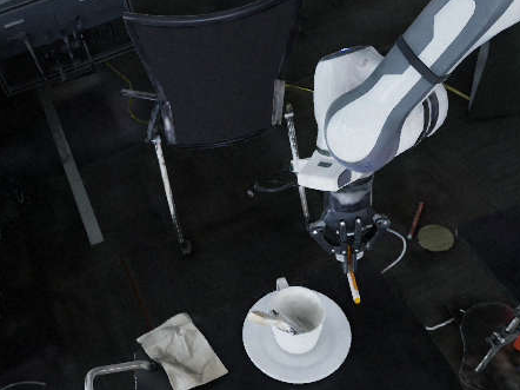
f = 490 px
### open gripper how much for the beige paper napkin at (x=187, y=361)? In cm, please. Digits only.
9.4

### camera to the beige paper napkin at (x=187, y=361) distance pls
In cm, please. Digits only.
87.5

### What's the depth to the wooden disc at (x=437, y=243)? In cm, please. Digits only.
177.0

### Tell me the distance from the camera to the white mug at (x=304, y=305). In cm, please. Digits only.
86.1

